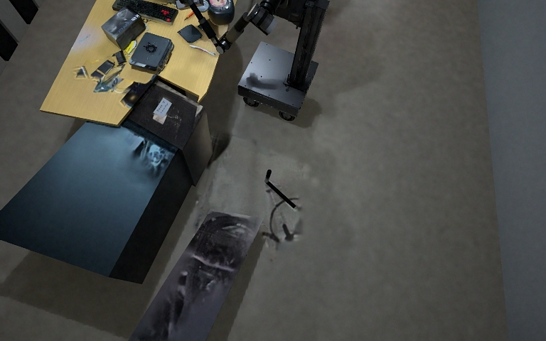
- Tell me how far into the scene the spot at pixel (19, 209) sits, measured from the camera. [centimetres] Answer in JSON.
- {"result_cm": 190}
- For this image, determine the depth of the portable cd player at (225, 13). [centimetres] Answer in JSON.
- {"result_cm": 235}
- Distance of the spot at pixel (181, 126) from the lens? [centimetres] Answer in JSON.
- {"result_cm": 218}
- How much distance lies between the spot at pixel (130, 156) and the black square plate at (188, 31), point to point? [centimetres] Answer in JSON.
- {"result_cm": 100}
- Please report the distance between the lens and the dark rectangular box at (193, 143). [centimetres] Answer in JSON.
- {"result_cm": 228}
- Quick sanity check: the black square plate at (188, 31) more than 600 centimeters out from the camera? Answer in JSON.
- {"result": false}
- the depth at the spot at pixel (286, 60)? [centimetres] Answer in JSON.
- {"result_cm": 288}
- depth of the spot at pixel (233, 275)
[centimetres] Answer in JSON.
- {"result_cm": 230}
